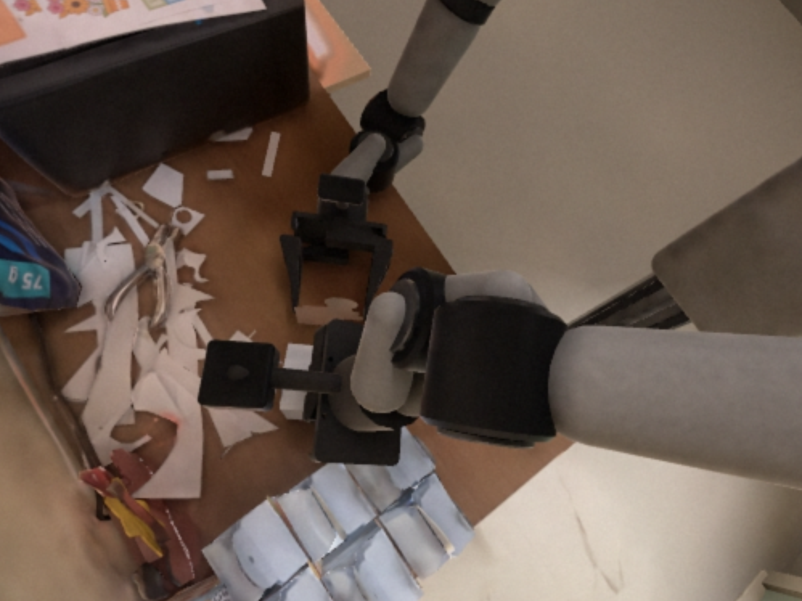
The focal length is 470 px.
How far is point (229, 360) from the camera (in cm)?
29.4
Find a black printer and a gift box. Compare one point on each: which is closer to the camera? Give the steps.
Black printer: pixel (148, 92), depth ≈ 47.3 cm
Gift box: pixel (265, 561), depth ≈ 37.8 cm
Comparison: 37.8 < 47.3
Closer: gift box
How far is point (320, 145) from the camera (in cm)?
62.0
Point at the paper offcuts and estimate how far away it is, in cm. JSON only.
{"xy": [175, 338], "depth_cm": 51.2}
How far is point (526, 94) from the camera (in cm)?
191.4
